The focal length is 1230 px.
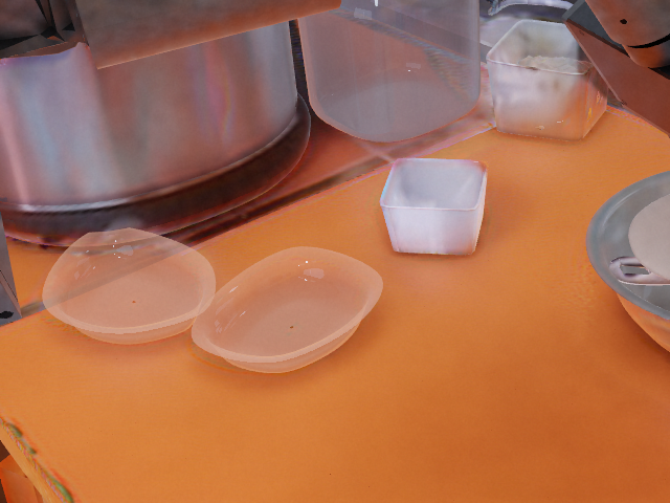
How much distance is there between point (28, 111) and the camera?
3.392 ft

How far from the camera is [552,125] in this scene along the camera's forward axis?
1178mm

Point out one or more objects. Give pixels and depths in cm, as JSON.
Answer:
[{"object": "white square tub", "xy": [452, 217], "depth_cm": 99.9}]

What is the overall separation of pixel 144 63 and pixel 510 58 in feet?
1.281

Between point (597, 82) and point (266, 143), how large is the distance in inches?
12.67

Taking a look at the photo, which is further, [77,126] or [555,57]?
[555,57]

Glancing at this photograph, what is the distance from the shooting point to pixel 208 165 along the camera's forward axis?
109.5 cm

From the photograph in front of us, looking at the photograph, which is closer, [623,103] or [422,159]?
[623,103]

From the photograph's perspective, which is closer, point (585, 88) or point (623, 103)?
point (623, 103)

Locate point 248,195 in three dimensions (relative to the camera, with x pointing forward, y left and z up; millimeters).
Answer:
(1116, 78, 51)

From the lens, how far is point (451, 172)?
41.96 inches

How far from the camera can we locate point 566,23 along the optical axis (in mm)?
696

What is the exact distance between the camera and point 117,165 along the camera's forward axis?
1060 mm

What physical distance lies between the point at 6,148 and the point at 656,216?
585 mm

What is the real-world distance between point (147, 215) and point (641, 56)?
54.9 centimetres

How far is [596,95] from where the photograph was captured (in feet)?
3.881

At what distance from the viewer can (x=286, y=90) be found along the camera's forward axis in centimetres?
116.3

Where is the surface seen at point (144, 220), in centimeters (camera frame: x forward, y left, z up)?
(107.0, 16.5, 2.7)
